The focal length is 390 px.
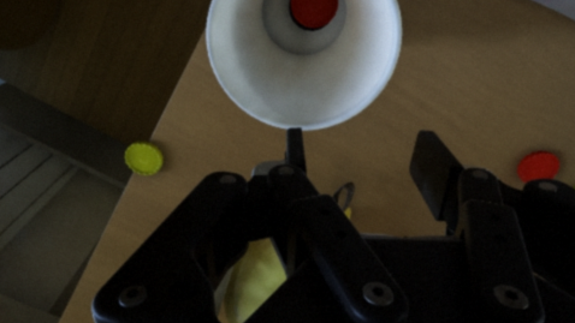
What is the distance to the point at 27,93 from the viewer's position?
3.627 feet

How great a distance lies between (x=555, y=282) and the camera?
0.118 meters

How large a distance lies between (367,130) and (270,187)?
0.703 feet

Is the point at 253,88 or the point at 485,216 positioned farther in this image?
the point at 253,88

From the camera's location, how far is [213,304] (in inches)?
3.21

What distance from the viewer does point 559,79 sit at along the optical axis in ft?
0.974

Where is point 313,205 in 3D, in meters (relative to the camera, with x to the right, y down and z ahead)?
(0.007, 0.011, 0.100)

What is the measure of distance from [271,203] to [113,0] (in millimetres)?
1049

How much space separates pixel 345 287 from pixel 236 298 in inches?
12.29

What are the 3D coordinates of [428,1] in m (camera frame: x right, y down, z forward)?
(0.100, -0.114, 0.272)

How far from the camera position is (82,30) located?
1.013m

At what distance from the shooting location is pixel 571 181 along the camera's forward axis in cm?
34.1

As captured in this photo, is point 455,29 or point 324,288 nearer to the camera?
point 324,288

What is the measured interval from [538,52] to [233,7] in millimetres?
232

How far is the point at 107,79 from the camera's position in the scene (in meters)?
1.078

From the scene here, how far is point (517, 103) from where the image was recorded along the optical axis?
1.008 ft

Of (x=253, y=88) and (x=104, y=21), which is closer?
(x=253, y=88)
